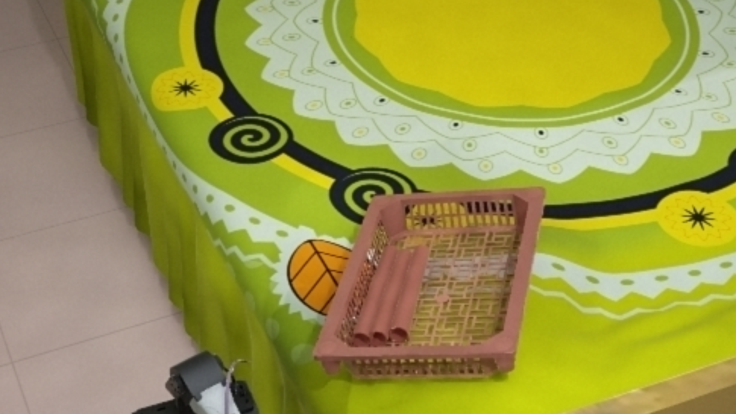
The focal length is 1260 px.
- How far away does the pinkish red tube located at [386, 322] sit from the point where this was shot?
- 2.29 m.
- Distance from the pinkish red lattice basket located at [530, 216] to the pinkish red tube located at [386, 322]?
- 0.36 m.
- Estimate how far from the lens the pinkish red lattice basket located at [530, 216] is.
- 2.41 m.
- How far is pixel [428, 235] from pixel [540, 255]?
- 0.25 m.
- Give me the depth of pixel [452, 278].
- 2.43 m.
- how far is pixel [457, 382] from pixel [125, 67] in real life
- 1.38 m.
